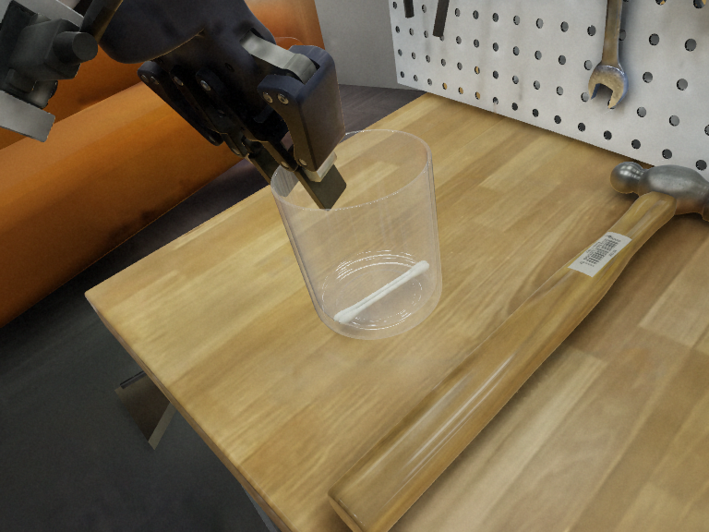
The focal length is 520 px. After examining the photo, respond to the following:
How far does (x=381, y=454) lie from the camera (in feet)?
0.739

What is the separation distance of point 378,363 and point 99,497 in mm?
1104

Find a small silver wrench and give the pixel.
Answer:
(612, 76)

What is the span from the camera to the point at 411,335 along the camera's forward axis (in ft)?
1.008

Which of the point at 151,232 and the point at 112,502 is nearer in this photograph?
the point at 112,502

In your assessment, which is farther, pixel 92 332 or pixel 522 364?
pixel 92 332

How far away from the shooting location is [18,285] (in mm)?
1466

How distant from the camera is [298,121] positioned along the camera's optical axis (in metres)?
0.226

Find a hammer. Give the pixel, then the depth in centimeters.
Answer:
(377,510), 20.8 centimeters

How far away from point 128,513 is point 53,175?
972mm

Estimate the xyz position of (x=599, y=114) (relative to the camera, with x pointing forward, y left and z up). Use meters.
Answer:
(0.412, -0.195, 0.121)

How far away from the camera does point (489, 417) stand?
0.240 m

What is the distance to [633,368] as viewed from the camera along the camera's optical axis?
0.260 metres

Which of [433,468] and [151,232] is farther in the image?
[151,232]

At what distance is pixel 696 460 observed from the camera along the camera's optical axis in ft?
0.720

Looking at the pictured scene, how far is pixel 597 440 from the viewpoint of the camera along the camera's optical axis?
0.770 ft

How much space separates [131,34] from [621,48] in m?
0.333

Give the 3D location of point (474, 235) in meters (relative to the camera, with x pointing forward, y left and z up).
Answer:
(0.371, -0.085, 0.021)

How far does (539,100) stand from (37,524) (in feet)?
4.161
